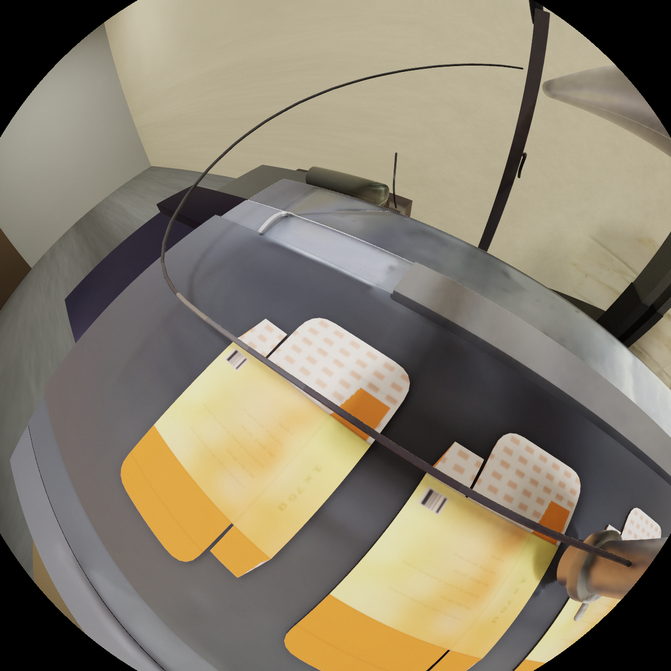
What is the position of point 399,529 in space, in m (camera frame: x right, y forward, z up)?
(0.035, 0.119, -0.108)

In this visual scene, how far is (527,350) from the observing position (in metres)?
0.163

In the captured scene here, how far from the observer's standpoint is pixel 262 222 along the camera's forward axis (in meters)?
0.274

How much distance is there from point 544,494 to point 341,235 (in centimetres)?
27.7

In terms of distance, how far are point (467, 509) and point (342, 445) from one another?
8.6 cm

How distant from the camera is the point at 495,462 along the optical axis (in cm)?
13.4

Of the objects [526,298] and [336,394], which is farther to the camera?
[526,298]

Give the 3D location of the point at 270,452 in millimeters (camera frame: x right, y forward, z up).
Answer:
(-39, 147, -70)

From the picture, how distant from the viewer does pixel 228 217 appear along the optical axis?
0.288 m

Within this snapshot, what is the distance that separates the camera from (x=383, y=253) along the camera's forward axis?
236mm

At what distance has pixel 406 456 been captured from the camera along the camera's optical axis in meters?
0.085

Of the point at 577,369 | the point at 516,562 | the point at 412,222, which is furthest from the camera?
the point at 412,222

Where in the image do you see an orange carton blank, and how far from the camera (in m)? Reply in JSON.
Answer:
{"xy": [239, 466], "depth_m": 0.142}

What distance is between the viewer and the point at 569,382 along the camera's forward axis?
0.479 feet

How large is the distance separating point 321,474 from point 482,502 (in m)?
0.094

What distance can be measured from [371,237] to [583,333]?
0.768 feet

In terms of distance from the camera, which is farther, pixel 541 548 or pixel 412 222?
pixel 412 222

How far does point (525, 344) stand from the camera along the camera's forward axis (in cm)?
16.5
